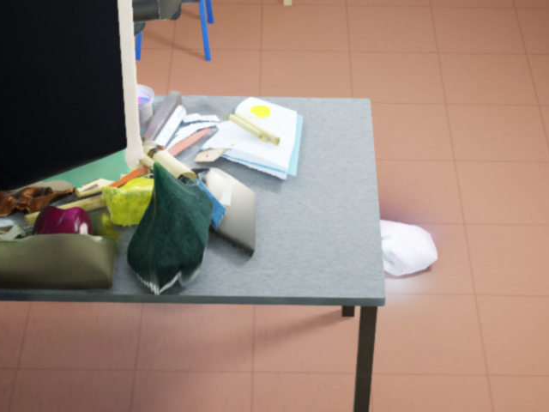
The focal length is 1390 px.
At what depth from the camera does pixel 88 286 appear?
389.3 cm

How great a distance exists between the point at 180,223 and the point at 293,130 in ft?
2.286

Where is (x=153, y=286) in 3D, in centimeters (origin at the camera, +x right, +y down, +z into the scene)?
(-33.7, 22.3, 385.1)

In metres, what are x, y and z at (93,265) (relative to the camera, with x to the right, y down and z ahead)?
(-0.505, 0.167, 3.883)

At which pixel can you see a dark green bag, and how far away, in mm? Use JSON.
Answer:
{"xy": [171, 251], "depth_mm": 3830}

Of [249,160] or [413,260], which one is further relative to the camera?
[413,260]

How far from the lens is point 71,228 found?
403.4 cm

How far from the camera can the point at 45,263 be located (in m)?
3.897

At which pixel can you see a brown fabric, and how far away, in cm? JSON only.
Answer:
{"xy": [35, 201], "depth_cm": 416.2}

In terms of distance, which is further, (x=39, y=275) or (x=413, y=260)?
(x=413, y=260)

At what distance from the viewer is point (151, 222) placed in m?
3.947

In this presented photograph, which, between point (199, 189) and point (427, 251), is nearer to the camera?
point (199, 189)

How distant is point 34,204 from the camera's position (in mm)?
4155

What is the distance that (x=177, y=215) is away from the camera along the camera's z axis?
12.776 ft

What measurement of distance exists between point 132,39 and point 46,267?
0.682 metres

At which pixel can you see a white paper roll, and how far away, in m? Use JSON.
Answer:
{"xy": [171, 123], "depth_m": 4.464}

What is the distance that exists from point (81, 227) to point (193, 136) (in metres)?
0.584

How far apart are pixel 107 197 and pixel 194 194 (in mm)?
307

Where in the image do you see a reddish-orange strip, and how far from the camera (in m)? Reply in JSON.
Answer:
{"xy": [176, 148], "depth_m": 4.387}

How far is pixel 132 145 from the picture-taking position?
3996mm

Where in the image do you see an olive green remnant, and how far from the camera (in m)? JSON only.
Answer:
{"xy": [44, 253], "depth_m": 3.919}

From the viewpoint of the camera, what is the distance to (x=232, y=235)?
403.2 cm
